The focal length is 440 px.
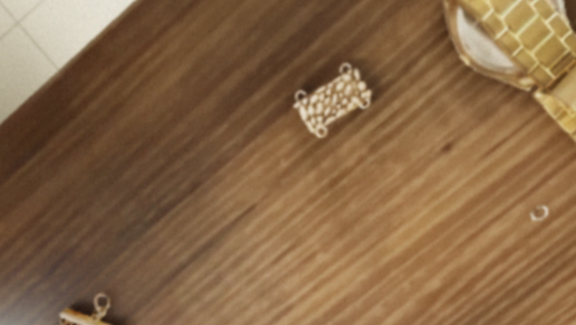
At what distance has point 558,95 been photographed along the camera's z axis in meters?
0.15

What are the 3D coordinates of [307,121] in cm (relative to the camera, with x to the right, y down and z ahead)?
(1.0, -1.6, 17.5)

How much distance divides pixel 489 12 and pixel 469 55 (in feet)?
0.05

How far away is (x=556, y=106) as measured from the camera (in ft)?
0.51

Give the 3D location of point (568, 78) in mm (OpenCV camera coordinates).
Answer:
(103, -31, 147)

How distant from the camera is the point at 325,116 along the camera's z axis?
17.4 centimetres

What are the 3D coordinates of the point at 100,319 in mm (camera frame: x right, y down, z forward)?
(-76, 66, 202)

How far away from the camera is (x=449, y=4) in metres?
0.15

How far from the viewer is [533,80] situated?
14.9cm

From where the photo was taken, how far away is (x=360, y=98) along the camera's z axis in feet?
0.56

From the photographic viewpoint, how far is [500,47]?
5.88 inches

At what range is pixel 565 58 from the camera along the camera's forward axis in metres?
0.15

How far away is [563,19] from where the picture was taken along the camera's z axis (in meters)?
0.14
